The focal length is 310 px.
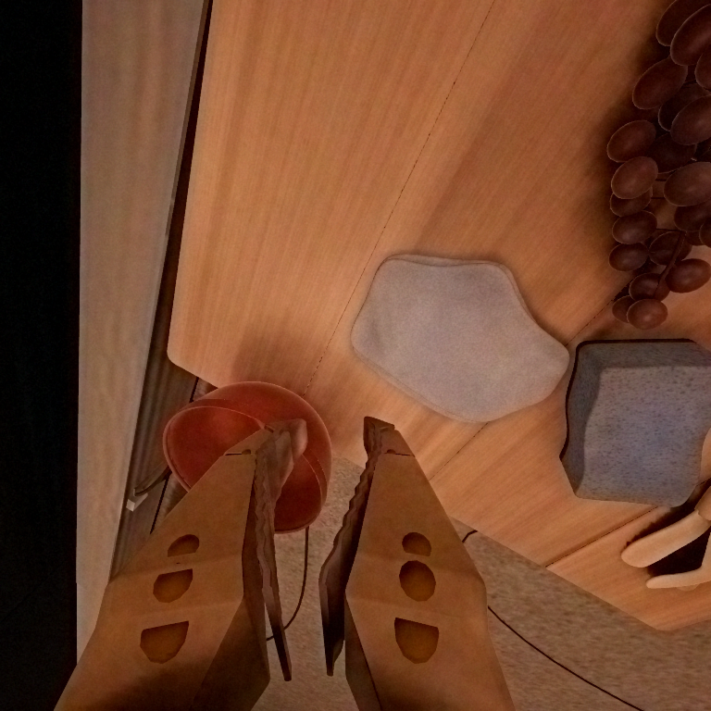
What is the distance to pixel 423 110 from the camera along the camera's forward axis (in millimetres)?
178

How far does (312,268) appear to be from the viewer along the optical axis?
0.782 ft

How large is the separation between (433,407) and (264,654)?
0.21 metres

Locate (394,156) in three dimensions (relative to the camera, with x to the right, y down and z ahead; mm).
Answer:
(24, -123, 192)

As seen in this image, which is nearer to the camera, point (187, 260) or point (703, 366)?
point (703, 366)

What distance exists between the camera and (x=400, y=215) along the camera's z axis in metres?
0.21

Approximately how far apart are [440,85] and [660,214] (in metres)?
0.14

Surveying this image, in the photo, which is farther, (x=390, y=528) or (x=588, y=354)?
(x=588, y=354)

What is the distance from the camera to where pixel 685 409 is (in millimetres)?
178

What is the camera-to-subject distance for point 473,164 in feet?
0.60

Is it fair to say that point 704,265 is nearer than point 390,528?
No

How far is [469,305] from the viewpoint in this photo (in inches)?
8.42

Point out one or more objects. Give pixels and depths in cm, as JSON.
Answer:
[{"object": "banana peel", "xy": [690, 524], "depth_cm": 24.1}, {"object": "grapes", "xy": [675, 149], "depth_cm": 14.1}, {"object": "blue sponge", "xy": [631, 450], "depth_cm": 19.8}]

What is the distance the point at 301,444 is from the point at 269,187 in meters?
0.18

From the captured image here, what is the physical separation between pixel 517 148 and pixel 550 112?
0.02m

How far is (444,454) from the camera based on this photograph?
29.0 cm

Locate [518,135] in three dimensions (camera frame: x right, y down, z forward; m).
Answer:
(0.091, -0.123, 0.172)

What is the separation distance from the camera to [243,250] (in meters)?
0.25
